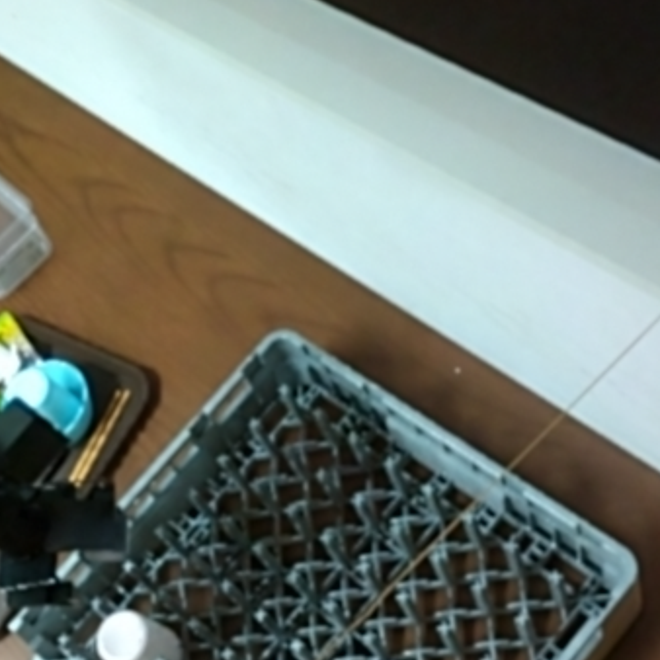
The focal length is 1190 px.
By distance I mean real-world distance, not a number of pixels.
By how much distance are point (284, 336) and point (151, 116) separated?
1.358ft

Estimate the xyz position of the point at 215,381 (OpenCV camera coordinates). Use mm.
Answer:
(-144, 65, 1488)

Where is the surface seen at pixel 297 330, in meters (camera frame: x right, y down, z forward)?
(-0.041, 0.002, 1.496)

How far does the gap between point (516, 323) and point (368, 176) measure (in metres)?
0.22

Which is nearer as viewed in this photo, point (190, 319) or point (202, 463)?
point (202, 463)

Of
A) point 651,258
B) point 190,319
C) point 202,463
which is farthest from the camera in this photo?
point 190,319

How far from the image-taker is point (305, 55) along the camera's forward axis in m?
1.22

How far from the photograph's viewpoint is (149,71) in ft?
4.79

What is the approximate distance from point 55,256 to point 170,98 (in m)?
0.32

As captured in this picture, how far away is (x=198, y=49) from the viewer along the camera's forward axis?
129.3 cm

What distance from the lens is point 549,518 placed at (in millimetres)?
1225

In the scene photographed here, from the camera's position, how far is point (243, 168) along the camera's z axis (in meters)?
1.50

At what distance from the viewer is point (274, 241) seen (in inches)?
62.14

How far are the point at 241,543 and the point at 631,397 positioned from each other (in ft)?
1.47

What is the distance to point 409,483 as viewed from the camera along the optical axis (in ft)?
4.37

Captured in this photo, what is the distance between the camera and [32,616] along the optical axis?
1.28 m
